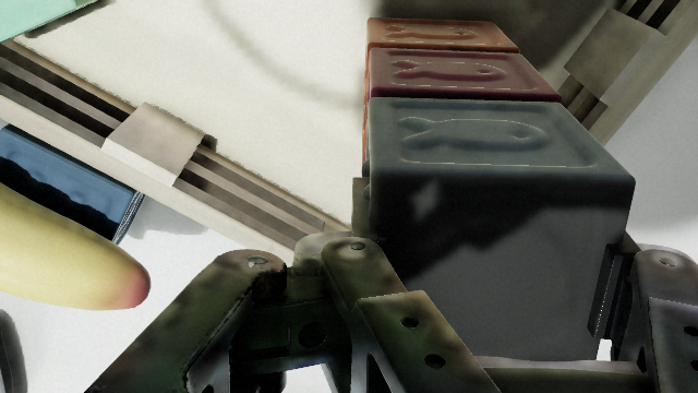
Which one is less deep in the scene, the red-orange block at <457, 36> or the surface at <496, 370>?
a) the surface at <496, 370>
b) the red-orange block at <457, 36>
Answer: a) the surface at <496, 370>
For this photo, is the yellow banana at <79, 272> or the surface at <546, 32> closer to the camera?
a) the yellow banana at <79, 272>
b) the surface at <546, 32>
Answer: a) the yellow banana at <79, 272>
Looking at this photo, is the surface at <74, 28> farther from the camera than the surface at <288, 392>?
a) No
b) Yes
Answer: a) No
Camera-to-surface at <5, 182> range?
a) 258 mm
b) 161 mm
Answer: a) 258 mm
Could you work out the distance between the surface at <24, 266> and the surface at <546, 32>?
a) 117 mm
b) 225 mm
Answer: b) 225 mm
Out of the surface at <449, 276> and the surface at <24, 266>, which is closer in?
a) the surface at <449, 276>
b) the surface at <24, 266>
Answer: a) the surface at <449, 276>
